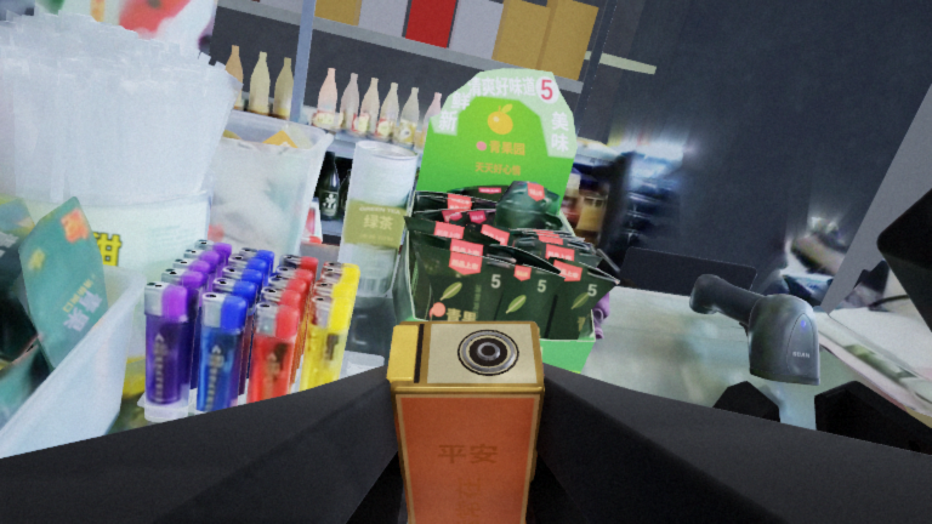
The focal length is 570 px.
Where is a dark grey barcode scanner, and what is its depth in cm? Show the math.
Pixel: (777, 354)
Edge pixels: (748, 363), (766, 296)
Apparent size = sqrt((766 - 748)^2 + (363 - 296)^2) = 69 px
Real size: about 6.9 cm
Distance = focal length * real size / apparent size = 570 * 6.9 / 69 = 57.0 cm
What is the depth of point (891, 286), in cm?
69.2
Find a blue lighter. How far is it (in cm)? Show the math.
Pixel: (229, 314)
Edge pixels: (200, 351), (242, 353)
Apparent size = sqrt((242 - 200)^2 + (353 - 351)^2) = 42 px
Real size: about 2.1 cm
Distance = focal length * real size / apparent size = 570 * 2.1 / 42 = 28.5 cm
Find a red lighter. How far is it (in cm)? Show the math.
Pixel: (271, 319)
Edge pixels: (251, 351), (293, 356)
Apparent size = sqrt((293 - 251)^2 + (356 - 351)^2) = 42 px
Real size: about 2.2 cm
Distance = focal length * real size / apparent size = 570 * 2.2 / 42 = 29.9 cm
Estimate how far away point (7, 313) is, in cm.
21.7
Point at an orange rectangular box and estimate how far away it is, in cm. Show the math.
Pixel: (473, 446)
Edge pixels: (394, 422), (540, 422)
Apparent size = 540 - 394 = 146 px
Real size: about 1.7 cm
Distance = focal length * real size / apparent size = 570 * 1.7 / 146 = 6.6 cm
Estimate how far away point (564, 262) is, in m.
0.417
